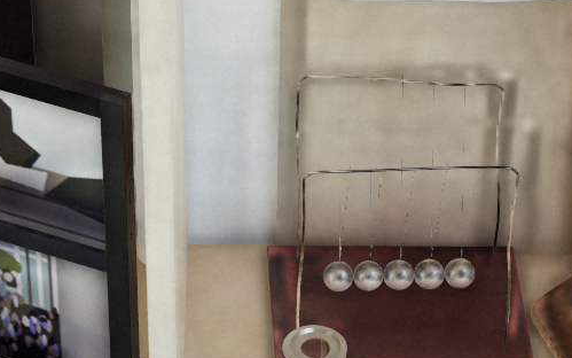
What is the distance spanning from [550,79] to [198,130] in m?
0.26

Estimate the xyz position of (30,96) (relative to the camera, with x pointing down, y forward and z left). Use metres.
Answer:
(-0.052, 1.651, 0.163)

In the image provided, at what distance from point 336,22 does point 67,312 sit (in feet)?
0.90

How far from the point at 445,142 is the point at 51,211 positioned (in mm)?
318

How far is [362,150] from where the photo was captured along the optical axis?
1876 mm

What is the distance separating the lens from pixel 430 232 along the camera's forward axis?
1.93 m

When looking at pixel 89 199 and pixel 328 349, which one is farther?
pixel 328 349

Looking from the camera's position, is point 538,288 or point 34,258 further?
point 538,288

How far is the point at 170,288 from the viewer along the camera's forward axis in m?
1.65

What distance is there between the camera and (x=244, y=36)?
1820 millimetres

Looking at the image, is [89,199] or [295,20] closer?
[89,199]

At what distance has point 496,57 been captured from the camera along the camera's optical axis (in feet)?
5.98

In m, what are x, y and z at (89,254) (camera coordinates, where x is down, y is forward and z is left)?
(0.050, 1.715, 0.130)

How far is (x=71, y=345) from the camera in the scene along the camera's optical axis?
1782mm

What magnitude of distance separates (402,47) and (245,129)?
137 millimetres

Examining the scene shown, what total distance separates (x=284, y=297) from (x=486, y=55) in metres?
0.23

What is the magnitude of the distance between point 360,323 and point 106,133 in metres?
0.31

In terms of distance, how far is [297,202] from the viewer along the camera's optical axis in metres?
1.91

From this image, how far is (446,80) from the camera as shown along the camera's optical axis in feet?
6.03

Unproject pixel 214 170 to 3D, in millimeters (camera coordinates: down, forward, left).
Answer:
(-6, 1898, 52)

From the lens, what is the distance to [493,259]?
6.314 feet
